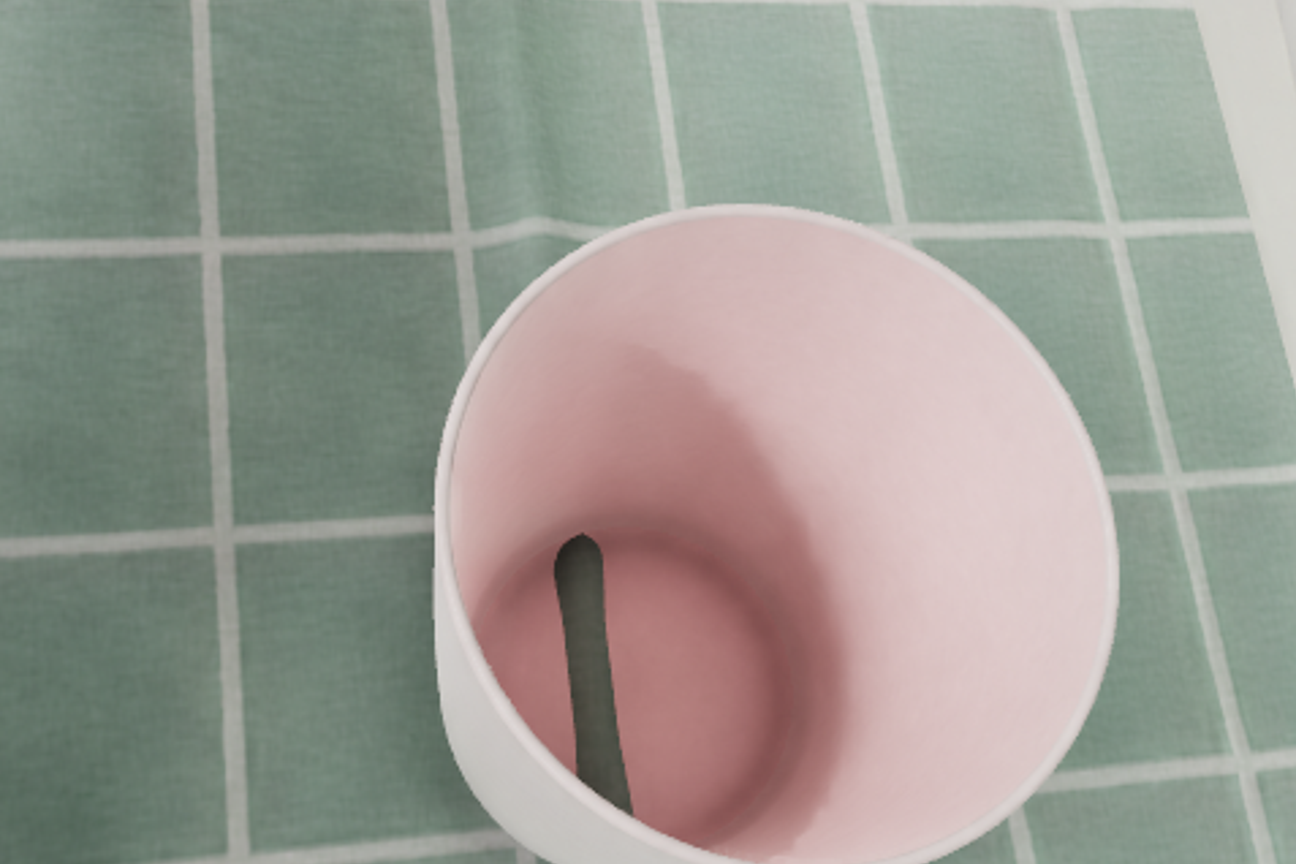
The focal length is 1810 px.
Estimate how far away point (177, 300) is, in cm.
27.6
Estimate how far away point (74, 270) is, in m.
0.275
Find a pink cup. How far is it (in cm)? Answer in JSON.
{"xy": [843, 544], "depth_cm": 25.4}
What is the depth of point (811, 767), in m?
0.255
